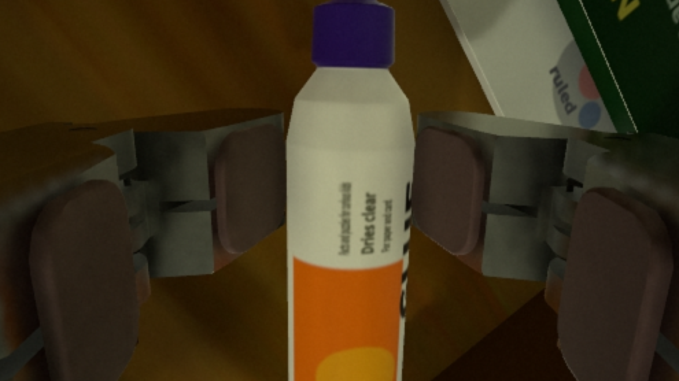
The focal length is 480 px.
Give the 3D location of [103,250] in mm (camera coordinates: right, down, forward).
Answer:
(-33, 8, 67)

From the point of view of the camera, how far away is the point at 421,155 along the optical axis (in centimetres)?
13.0

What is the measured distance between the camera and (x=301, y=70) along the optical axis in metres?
0.18

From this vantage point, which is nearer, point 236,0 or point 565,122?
point 236,0

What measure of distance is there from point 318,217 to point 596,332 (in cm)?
7.5

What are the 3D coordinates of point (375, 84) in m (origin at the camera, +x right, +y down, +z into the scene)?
(0.009, -0.027, 0.125)

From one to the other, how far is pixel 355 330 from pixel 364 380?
0.054 feet

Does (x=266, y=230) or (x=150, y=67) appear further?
(x=150, y=67)

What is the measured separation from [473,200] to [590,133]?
1.08 inches

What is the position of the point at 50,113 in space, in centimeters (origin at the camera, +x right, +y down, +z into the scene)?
(-9.7, -2.6, 16.3)

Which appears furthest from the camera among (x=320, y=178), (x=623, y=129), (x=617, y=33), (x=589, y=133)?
(x=623, y=129)

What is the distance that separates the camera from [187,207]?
10.9 cm

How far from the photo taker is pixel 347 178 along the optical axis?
12.3 cm

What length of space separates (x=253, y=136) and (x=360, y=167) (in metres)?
0.03

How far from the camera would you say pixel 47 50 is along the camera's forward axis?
15.8cm

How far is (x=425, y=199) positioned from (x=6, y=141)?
0.305 ft

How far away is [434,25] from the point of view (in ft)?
0.63

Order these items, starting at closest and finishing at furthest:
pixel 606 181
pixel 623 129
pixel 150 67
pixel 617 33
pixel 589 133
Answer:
pixel 606 181
pixel 589 133
pixel 150 67
pixel 617 33
pixel 623 129

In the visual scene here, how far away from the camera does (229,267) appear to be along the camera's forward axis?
7.70 inches

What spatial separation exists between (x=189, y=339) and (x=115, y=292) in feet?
0.46

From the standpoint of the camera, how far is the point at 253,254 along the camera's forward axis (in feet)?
0.65

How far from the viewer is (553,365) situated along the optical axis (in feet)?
0.69

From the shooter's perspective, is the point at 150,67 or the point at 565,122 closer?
the point at 150,67
